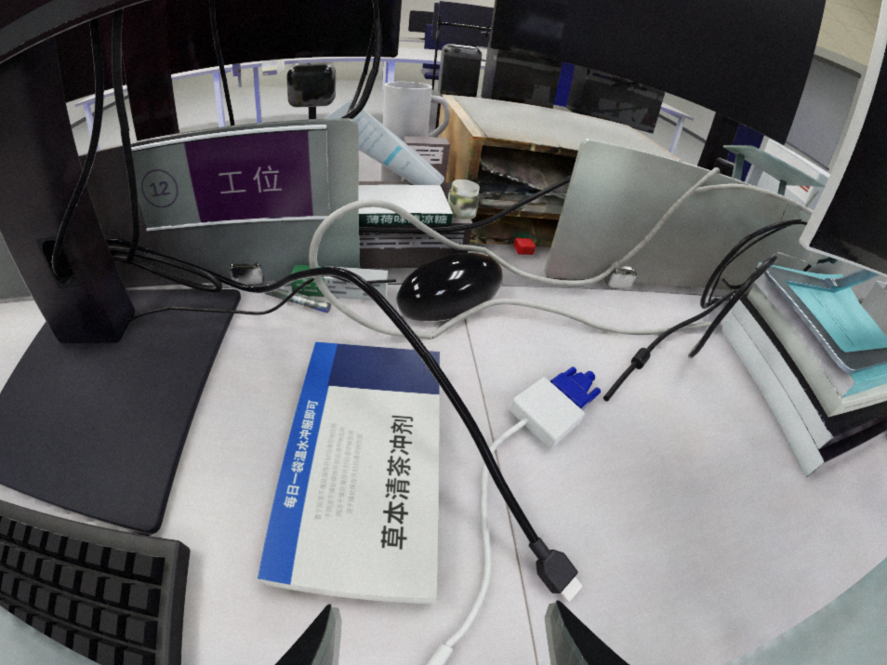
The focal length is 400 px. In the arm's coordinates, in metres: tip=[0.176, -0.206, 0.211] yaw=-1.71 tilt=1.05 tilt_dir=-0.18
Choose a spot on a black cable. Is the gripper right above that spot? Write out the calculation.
Black cable: at (560, 579)
Going straight down, the gripper lands at: (418, 635)
Gap right in the image ≈ 0.083 m
Gap up in the image ≈ 0.028 m
Image right, in the arm's axes = (cos(yaw), sin(yaw)) = (cos(-1.71), sin(-1.71)) = (-0.139, -0.990)
Image up, in the arm's axes = (-sin(yaw), cos(yaw)) = (0.990, -0.139)
Move = gap right × image right + gap up × image up = 0.083 × (-0.139, -0.990) + 0.028 × (0.990, -0.139) = (0.016, -0.086) m
Target = tip + move = (0.176, -0.206) + (0.016, -0.086) = (0.192, -0.292) m
Length of the move = √(0.016² + (-0.086)²) = 0.087 m
Lined up (within 0.02 m)? 0.087 ≥ 0.02, so no
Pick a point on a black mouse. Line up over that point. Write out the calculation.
Black mouse: at (439, 285)
Going straight down, the gripper lands at: (418, 635)
Gap right in the image ≈ 0.013 m
Gap up in the image ≈ 0.265 m
Image right, in the arm's axes = (cos(yaw), sin(yaw)) = (cos(-1.71), sin(-1.71)) = (-0.139, -0.990)
Image up, in the arm's axes = (-sin(yaw), cos(yaw)) = (0.990, -0.139)
Move = gap right × image right + gap up × image up = 0.013 × (-0.139, -0.990) + 0.265 × (0.990, -0.139) = (0.261, -0.050) m
Target = tip + move = (0.176, -0.206) + (0.261, -0.050) = (0.437, -0.256) m
Length of the move = √(0.261² + (-0.050)²) = 0.266 m
Lined up before the move (within 0.02 m)? 0.266 ≥ 0.02, so no
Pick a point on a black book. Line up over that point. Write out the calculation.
Black book: at (792, 380)
Going straight down, the gripper lands at: (418, 635)
Gap right in the image ≈ 0.381 m
Gap up in the image ≈ 0.162 m
Image right, in the arm's axes = (cos(yaw), sin(yaw)) = (cos(-1.71), sin(-1.71)) = (-0.139, -0.990)
Image up, in the arm's axes = (-sin(yaw), cos(yaw)) = (0.990, -0.139)
Move = gap right × image right + gap up × image up = 0.381 × (-0.139, -0.990) + 0.162 × (0.990, -0.139) = (0.107, -0.400) m
Target = tip + move = (0.176, -0.206) + (0.107, -0.400) = (0.283, -0.606) m
Length of the move = √(0.107² + (-0.400)²) = 0.414 m
Lined up before the move (within 0.02 m)? 0.414 ≥ 0.02, so no
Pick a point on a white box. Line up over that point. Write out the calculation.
White box: at (359, 442)
Going straight down, the gripper lands at: (418, 635)
Gap right in the image ≈ -0.040 m
Gap up in the image ≈ 0.118 m
Image right, in the arm's axes = (cos(yaw), sin(yaw)) = (cos(-1.71), sin(-1.71)) = (-0.139, -0.990)
Image up, in the arm's axes = (-sin(yaw), cos(yaw)) = (0.990, -0.139)
Move = gap right × image right + gap up × image up = -0.040 × (-0.139, -0.990) + 0.118 × (0.990, -0.139) = (0.122, 0.023) m
Target = tip + move = (0.176, -0.206) + (0.122, 0.023) = (0.298, -0.183) m
Length of the move = √(0.122² + 0.023²) = 0.124 m
Lined up before the move (within 0.02 m)? 0.124 ≥ 0.02, so no
